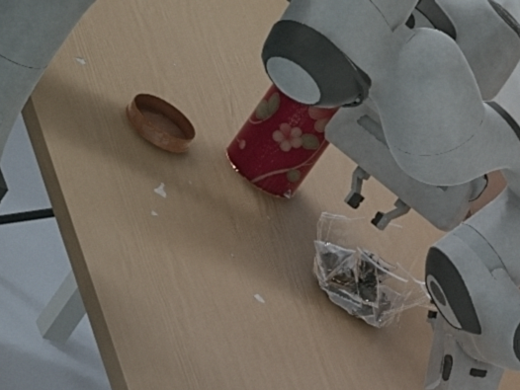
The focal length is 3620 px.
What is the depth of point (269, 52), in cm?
374.0
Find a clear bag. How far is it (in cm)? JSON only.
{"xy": [392, 247], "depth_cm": 439.1}
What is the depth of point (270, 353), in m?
4.134
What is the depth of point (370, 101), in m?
4.316
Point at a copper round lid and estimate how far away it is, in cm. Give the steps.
Location: (168, 133)
Opposite edges: (130, 102), (190, 142)
Size in the image = √((190 − 130)² + (142 − 102)²) = 72 px
Physical size ≈ 8.8 cm
Distance = focal length × physical size / size in the image = 3620 × 8.8 / 72 = 442.4 cm
